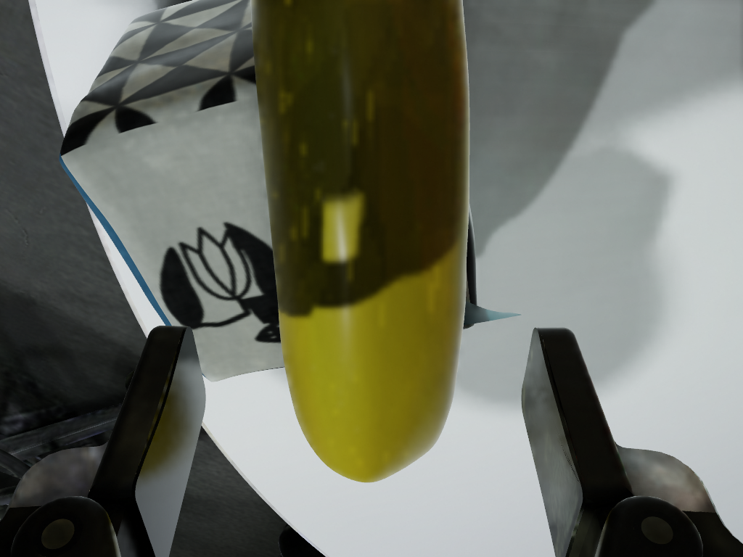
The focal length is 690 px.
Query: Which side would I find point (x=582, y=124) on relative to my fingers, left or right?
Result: right
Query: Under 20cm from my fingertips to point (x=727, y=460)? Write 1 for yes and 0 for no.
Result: 0
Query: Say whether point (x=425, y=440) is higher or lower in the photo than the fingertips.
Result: lower
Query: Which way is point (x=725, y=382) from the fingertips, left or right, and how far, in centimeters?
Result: right 15.8
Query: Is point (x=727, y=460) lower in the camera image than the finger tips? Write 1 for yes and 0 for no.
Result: 1
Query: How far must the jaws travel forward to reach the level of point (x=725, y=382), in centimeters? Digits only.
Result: 11.2
